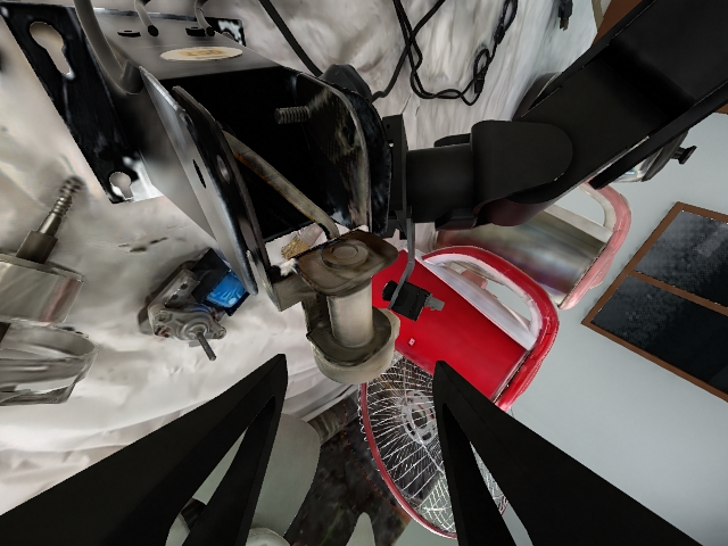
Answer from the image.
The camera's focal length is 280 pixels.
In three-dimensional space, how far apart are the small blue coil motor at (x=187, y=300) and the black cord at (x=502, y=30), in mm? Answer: 479
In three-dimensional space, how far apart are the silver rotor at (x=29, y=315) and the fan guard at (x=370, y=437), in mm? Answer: 429
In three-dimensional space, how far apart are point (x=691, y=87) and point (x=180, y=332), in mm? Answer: 364
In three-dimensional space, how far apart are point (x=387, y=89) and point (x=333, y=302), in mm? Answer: 243
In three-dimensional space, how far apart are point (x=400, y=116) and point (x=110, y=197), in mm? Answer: 190
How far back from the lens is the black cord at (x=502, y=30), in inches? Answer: 14
